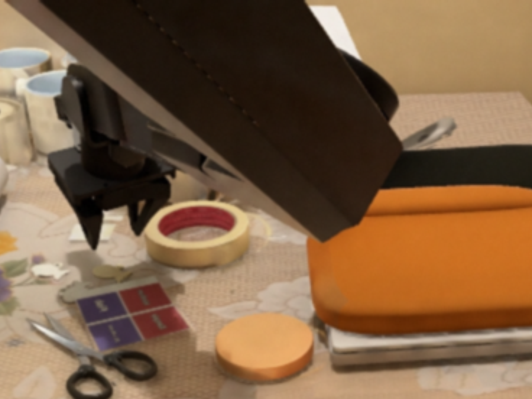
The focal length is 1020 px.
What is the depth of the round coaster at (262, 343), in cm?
90.6
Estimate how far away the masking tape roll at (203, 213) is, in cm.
104.0
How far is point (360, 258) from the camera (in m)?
0.974
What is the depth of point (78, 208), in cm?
94.7
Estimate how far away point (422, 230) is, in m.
1.020
